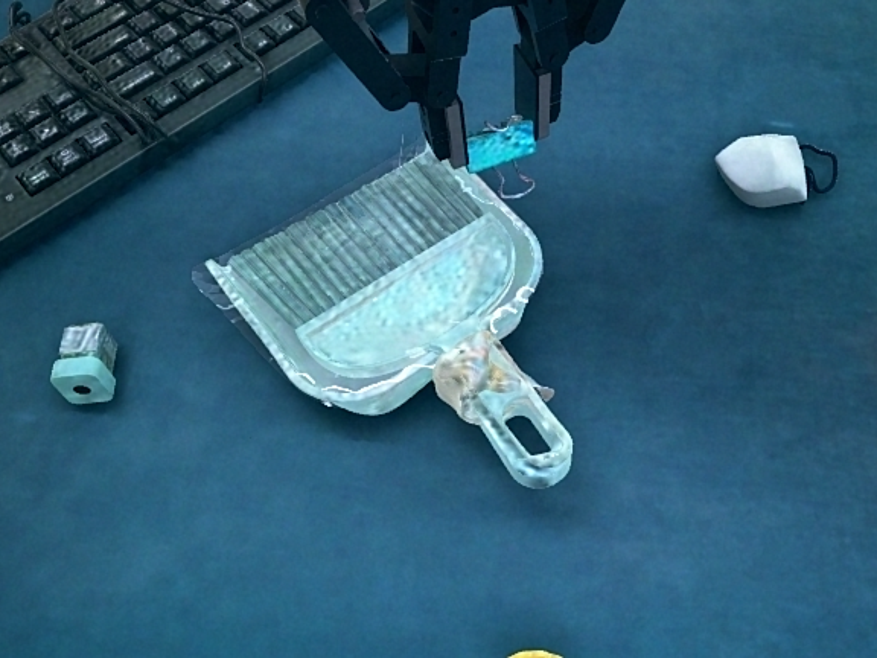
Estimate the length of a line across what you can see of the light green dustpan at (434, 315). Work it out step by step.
True size ~ 12.9 cm
Edge pixels: (342, 408), (526, 224)
Size in pixels = sqrt((526 - 342)**2 + (408 - 224)**2) = 260 px
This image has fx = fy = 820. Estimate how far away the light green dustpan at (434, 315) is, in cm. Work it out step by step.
Distance from the camera = focal length * true size / size in pixels = 820 * 12.9 / 260 = 40.7 cm
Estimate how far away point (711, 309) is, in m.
0.41
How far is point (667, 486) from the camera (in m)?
0.37
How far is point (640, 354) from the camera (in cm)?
40.4
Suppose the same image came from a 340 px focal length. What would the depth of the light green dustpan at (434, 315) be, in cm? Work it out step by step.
Distance from the camera = focal length * true size / size in pixels = 340 * 12.9 / 260 = 16.9 cm
